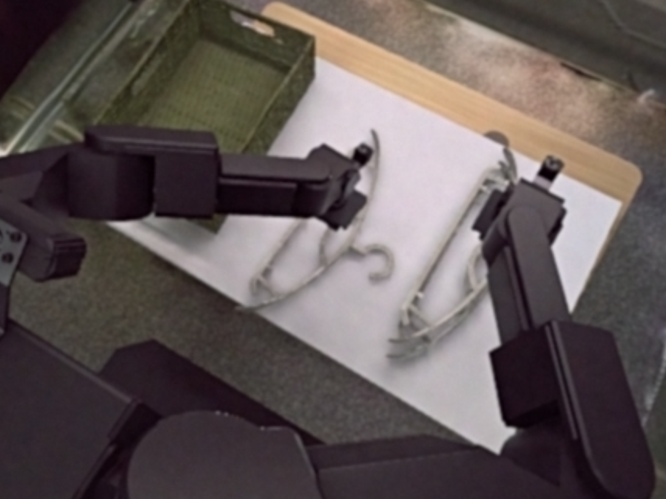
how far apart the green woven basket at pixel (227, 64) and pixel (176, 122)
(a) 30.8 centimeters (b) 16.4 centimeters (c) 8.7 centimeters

b

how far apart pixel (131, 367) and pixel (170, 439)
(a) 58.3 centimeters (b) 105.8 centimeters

b

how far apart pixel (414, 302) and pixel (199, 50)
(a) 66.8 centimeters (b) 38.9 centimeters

a

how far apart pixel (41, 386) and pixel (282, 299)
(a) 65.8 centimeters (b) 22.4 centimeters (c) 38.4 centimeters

a

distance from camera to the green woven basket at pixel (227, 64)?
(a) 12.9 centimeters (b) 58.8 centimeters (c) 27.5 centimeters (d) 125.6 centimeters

d

